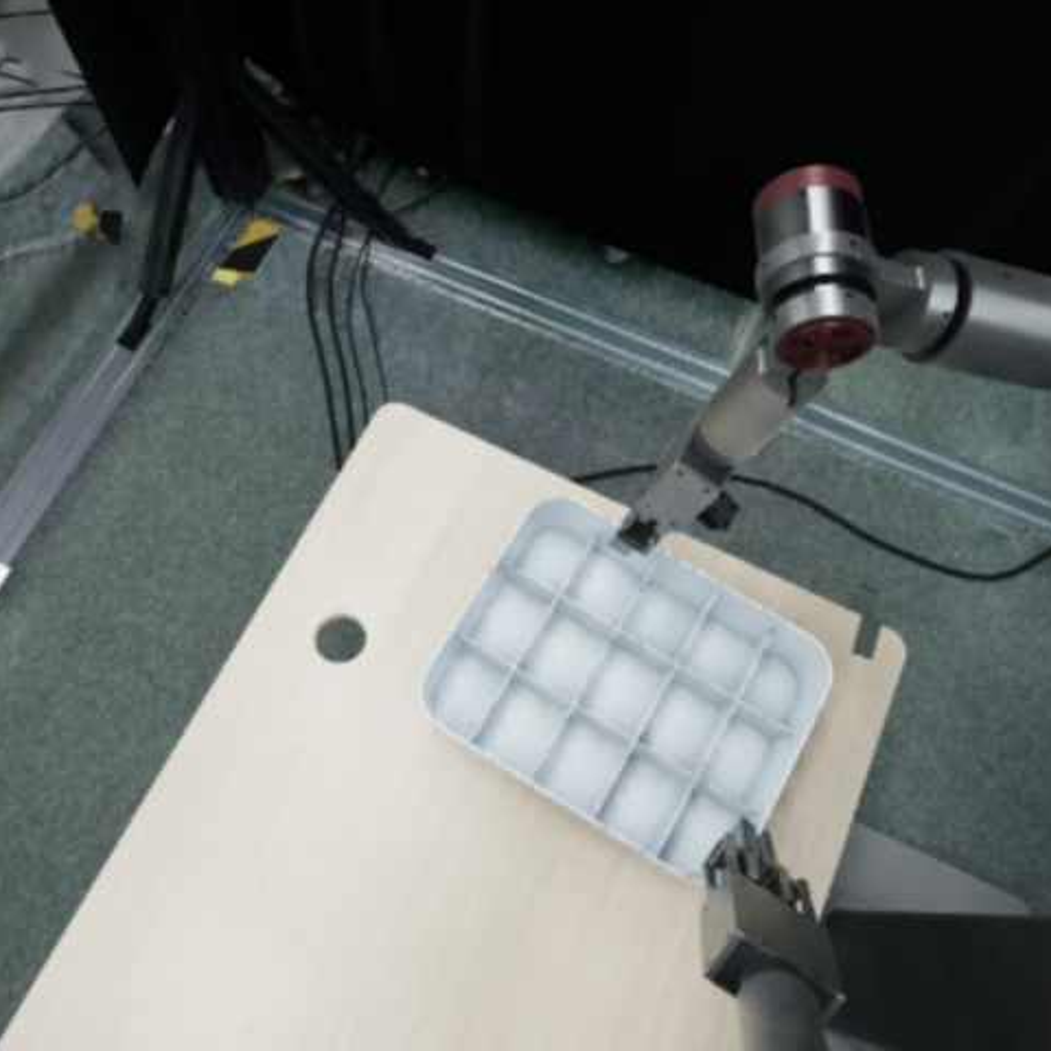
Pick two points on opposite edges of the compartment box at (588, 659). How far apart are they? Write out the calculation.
Actual size ~ 32.1 cm
Endpoints: (475, 589), (785, 781)
Size in the image = sqrt((785 - 475)**2 + (781 - 589)**2) = 365 px
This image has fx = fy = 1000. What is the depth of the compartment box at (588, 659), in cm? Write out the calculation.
Depth = focal length * actual size / size in the image = 1000 * 32.1 / 365 = 87.9 cm
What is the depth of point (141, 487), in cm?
161.4
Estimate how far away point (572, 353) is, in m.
1.774
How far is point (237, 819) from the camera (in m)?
0.891
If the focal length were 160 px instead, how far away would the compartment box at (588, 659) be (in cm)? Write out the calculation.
Depth = focal length * actual size / size in the image = 160 * 32.1 / 365 = 14.1 cm
